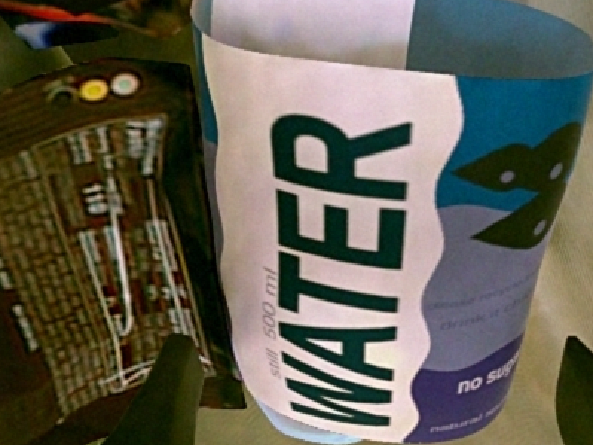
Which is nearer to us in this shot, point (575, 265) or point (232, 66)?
point (232, 66)
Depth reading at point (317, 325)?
12.8 cm
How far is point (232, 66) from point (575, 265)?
10.5 cm
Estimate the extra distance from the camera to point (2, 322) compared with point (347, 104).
4.8 cm
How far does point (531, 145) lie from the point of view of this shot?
10.1 cm
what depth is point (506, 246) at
11.4 cm
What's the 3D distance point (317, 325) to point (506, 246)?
3.9 cm
